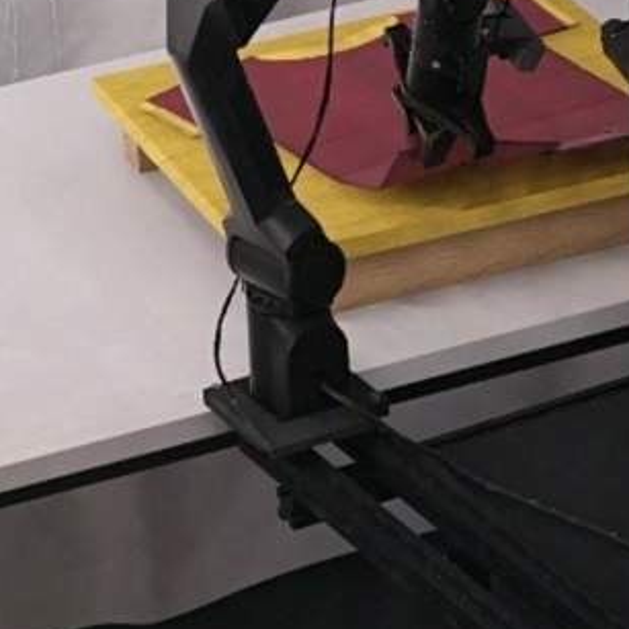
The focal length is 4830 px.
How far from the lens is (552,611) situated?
3.87 metres

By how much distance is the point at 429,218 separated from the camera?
431.1 cm

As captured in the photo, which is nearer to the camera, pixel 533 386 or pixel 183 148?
pixel 183 148

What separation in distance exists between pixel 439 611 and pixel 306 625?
144.9 centimetres

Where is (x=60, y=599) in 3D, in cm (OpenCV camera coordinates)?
(-27.5, 30.8, 522.6)

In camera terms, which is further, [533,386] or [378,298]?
[533,386]

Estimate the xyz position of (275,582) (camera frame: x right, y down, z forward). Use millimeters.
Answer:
(-44, 300, 5413)

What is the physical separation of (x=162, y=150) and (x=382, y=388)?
369 millimetres

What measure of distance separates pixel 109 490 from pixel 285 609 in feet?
0.96

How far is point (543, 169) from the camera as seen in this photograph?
14.394 ft

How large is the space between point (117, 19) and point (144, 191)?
0.42m

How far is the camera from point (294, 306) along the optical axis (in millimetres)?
4078

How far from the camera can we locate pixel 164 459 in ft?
13.93

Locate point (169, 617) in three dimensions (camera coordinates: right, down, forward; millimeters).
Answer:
(-158, 330, 5258)

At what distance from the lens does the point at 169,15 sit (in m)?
3.96

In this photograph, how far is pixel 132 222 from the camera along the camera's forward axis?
4.53 m

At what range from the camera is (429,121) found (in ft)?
13.82

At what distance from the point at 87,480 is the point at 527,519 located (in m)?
0.43

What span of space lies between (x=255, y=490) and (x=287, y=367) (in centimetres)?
119.7

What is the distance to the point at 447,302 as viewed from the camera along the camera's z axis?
4.34 m
